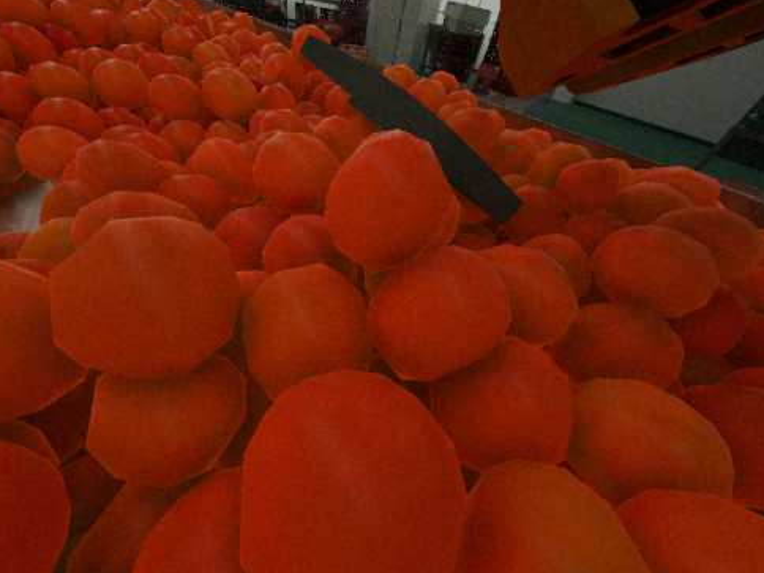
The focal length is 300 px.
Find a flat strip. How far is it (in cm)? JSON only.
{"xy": [370, 95], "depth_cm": 12.5}
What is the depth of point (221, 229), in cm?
9.9
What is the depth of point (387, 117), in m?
0.124
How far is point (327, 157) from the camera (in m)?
0.098
